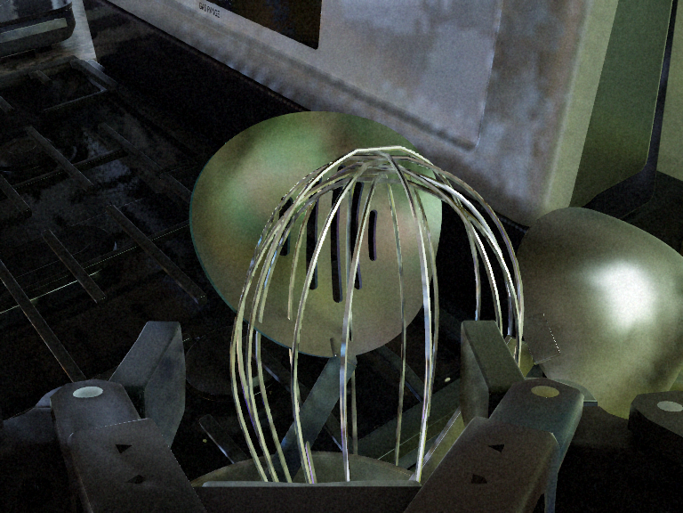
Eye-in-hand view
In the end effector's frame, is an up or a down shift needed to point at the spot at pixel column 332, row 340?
down
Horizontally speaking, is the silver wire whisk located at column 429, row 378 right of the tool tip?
yes
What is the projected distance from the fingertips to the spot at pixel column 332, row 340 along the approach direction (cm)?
7.2 centimeters
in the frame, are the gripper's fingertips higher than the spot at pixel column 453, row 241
no
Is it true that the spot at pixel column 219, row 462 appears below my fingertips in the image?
yes
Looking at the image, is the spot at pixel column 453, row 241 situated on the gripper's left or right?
right
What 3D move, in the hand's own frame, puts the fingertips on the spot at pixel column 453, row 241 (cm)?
8.2 centimeters right; 6.3 centimeters down; 38.4 centimeters forward
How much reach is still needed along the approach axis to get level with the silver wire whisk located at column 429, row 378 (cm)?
0.8 centimeters
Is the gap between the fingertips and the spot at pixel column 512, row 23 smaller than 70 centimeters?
yes
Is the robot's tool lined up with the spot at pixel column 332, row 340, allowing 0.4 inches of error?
no
